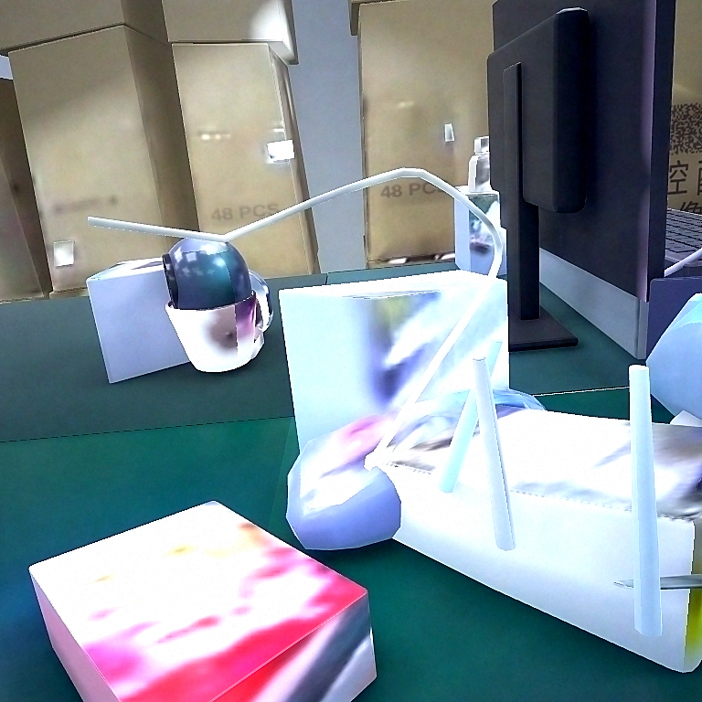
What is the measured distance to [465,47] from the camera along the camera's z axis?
1.615 m

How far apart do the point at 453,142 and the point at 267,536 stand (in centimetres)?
152.9

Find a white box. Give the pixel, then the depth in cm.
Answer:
(557, 525), 30.6 cm

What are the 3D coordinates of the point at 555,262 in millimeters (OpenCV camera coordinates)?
(288, -124, 900)

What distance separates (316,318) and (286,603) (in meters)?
0.208

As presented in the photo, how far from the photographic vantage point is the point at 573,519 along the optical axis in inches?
11.75

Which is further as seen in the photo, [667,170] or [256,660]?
[667,170]

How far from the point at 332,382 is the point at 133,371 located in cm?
38.2

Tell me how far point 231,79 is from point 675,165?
1060 millimetres

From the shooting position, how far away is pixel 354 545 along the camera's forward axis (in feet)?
1.273

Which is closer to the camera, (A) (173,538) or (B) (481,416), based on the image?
(B) (481,416)

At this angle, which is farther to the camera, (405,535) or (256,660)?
(405,535)

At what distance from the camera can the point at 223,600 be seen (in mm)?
285

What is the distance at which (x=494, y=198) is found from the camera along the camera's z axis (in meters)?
1.031

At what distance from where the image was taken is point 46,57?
1.641 meters

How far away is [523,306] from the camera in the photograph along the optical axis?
76.6 cm

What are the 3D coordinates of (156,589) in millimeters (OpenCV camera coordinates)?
(-90, 111, 297)

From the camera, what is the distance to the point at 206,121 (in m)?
1.641
